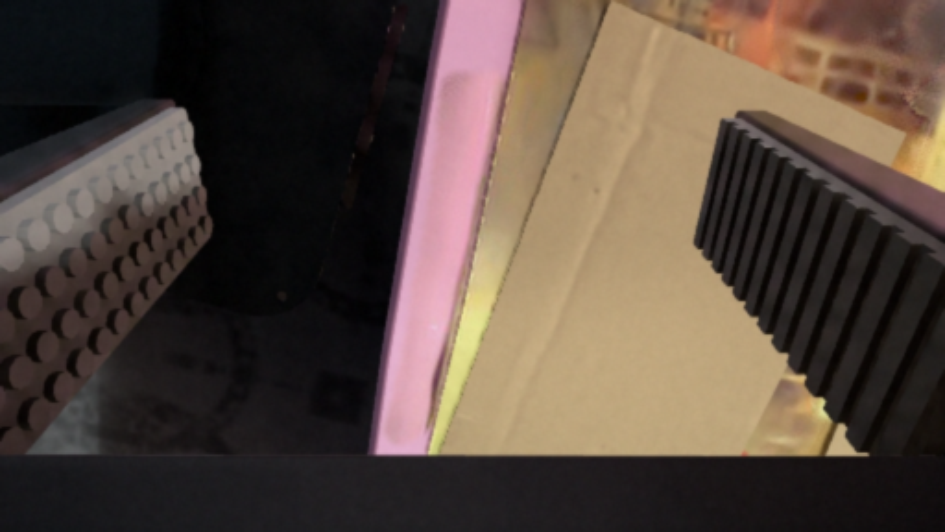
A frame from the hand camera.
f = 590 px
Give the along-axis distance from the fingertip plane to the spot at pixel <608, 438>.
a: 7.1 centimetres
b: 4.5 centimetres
a: 7.1 centimetres
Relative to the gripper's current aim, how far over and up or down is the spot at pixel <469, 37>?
0.4 centimetres right, 0.5 centimetres up
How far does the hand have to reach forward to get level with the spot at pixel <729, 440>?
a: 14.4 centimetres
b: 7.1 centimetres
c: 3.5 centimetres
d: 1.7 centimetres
b: 7.1 centimetres
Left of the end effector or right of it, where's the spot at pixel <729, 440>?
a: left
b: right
b: right
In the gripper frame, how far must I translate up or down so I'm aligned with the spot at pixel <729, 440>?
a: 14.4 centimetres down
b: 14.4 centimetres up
a: 14.4 centimetres down
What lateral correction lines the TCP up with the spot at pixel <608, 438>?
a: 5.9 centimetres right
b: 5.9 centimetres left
a: 5.9 centimetres right
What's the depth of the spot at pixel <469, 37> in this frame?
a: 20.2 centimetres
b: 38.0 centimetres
a: 20.2 centimetres
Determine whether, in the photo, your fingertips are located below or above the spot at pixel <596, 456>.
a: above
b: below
a: above
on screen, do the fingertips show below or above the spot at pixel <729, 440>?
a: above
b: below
a: above
